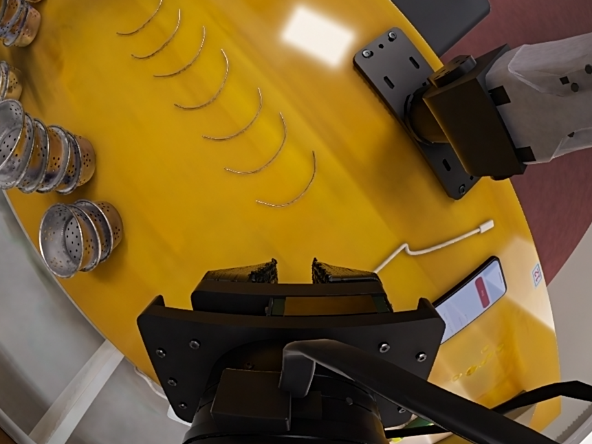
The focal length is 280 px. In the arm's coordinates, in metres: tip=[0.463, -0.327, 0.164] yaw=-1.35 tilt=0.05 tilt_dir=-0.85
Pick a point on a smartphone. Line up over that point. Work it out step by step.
Smartphone: at (459, 311)
Spot straight below the gripper: (292, 224)
Error right in the image ≈ 0.223 m
Error up in the image ≈ -0.131 m
Image right, in the arm's axes = (cos(yaw), sin(yaw)) = (cos(-1.35), sin(-1.35)) = (0.219, -0.976)
Image up, in the arm's axes = (-sin(yaw), cos(yaw)) = (0.976, 0.219)
Move = error right × image right + error up × image up = 0.223 × (0.219, -0.976) + (-0.131) × (0.976, 0.219) = (-0.079, -0.246) m
Target = tip + move = (0.463, -0.327) + (-0.079, -0.246) = (0.384, -0.573) m
Distance to move = √((-0.079)² + (-0.246)²) = 0.258 m
Lined up before the move (within 0.02 m)? 0.258 ≥ 0.02, so no
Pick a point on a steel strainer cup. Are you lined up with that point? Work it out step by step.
Steel strainer cup: at (71, 249)
Spot straight below the gripper: (292, 224)
Error right in the image ≈ -0.248 m
Error up in the image ≈ -0.020 m
Image right, in the arm's axes = (cos(yaw), sin(yaw)) = (cos(-1.35), sin(-1.35)) = (0.219, -0.976)
Image up, in the arm's axes = (-sin(yaw), cos(yaw)) = (0.976, 0.219)
Move = error right × image right + error up × image up = -0.248 × (0.219, -0.976) + (-0.020) × (0.976, 0.219) = (-0.074, 0.238) m
Target = tip + move = (0.463, -0.327) + (-0.074, 0.238) = (0.389, -0.089) m
Distance to move = √((-0.074)² + 0.238²) = 0.249 m
Lined up (within 0.02 m)? 0.249 ≥ 0.02, so no
